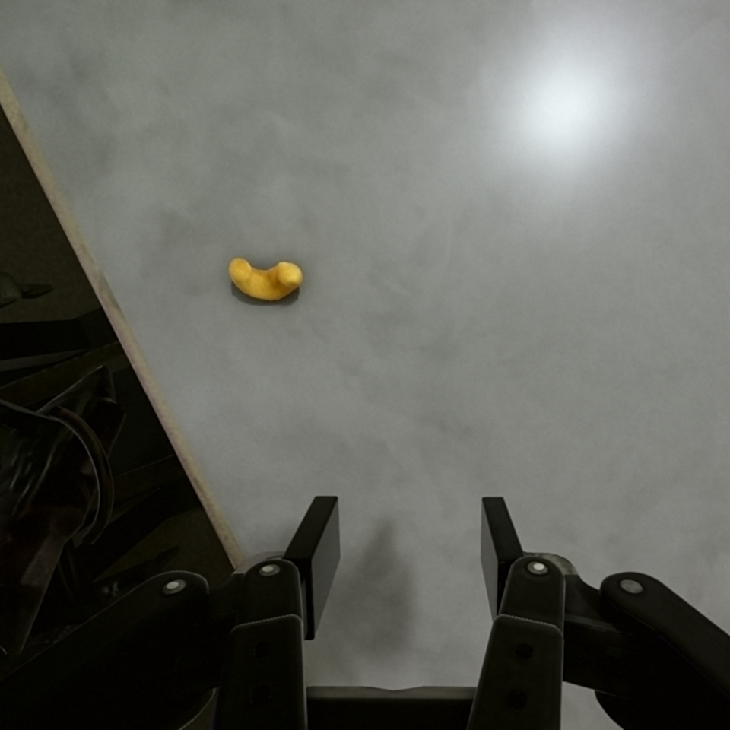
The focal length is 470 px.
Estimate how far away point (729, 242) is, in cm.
26.4
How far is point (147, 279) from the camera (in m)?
0.265
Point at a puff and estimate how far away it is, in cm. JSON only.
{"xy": [290, 274], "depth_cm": 23.8}
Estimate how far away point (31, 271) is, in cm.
100.2
